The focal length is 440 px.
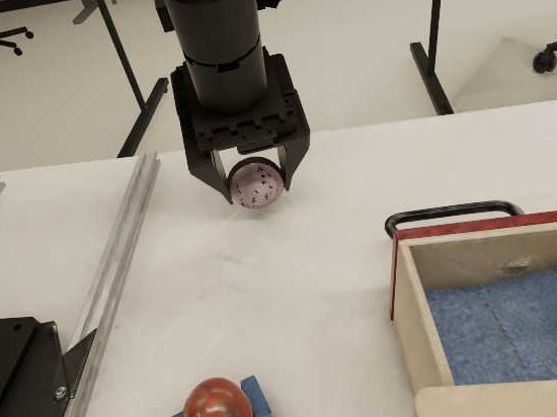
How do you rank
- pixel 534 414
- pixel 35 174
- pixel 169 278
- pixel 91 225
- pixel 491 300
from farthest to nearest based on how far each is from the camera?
pixel 35 174
pixel 91 225
pixel 169 278
pixel 491 300
pixel 534 414

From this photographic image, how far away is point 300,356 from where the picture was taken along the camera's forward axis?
320 millimetres

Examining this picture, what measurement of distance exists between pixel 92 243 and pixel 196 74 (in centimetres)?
23.2

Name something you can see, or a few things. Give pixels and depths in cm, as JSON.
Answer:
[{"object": "cupcake", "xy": [253, 189], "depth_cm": 39.7}, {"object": "red tomato", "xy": [218, 408], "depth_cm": 24.6}]

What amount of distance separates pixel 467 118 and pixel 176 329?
392 millimetres

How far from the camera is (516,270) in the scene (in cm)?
28.4

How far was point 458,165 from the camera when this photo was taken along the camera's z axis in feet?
1.49

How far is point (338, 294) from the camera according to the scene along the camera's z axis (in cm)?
35.7

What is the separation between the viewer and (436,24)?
176.4 centimetres

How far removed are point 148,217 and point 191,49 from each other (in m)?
0.23

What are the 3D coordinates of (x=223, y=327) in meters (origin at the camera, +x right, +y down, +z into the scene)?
(-0.044, 0.095, 0.350)

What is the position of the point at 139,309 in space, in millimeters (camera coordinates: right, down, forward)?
(-121, 87, 376)

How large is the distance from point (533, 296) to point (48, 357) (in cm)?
33.9

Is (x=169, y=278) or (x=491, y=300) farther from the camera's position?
(x=169, y=278)

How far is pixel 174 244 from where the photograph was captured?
0.43 metres

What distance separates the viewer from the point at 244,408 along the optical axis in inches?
9.99

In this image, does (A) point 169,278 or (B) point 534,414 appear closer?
(B) point 534,414

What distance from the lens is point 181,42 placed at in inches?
11.58
